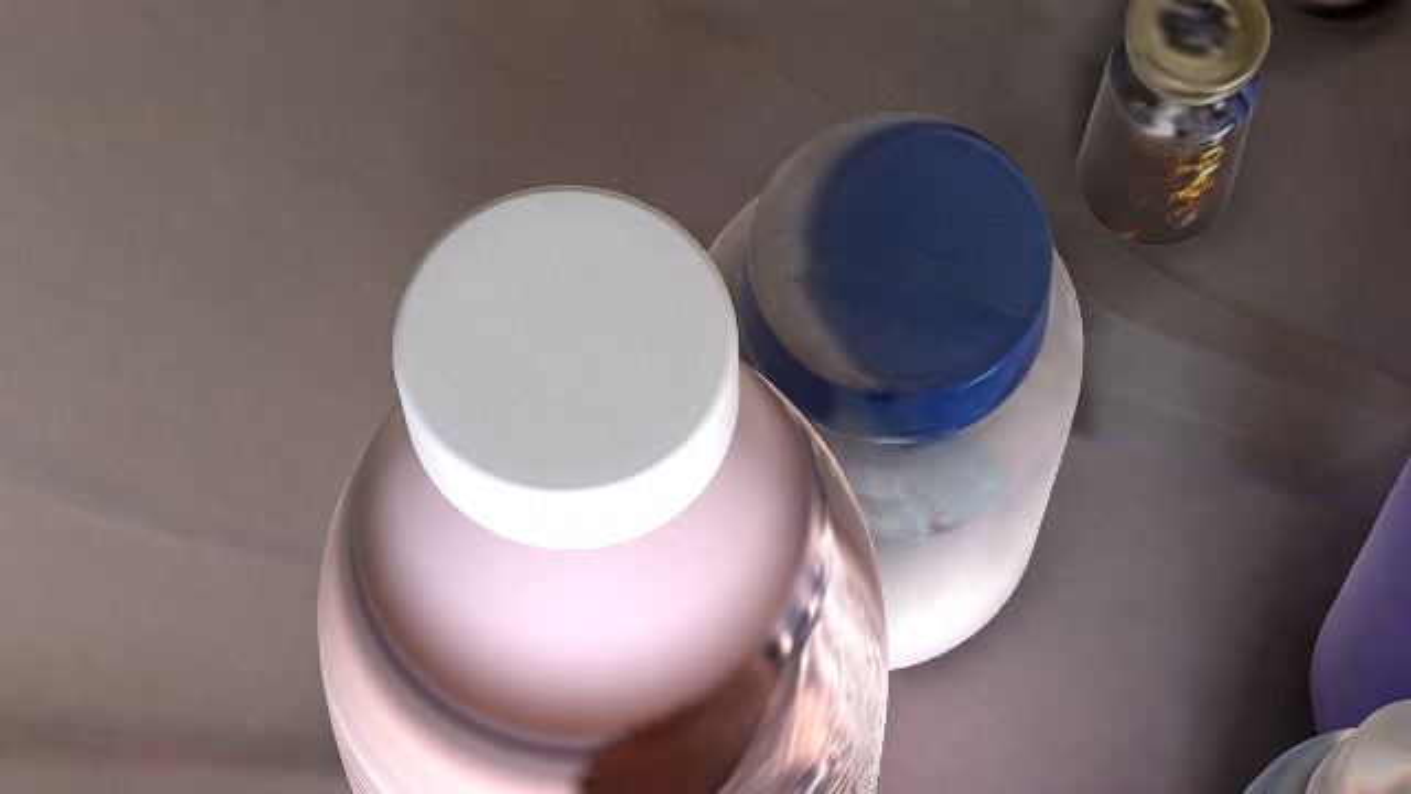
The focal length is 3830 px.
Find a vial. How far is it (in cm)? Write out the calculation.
Pixel: (1178, 76)
Edge pixels: (1098, 94), (1245, 134)
Size in pixels = sqrt((1245 - 1098)**2 + (134 - 94)**2) = 152 px
Real size ~ 2.3 cm
Depth = focal length * real size / size in pixels = 3830 * 2.3 / 152 = 58.0 cm
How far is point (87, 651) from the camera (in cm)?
56.9
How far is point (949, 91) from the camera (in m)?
0.608
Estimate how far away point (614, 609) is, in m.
0.336
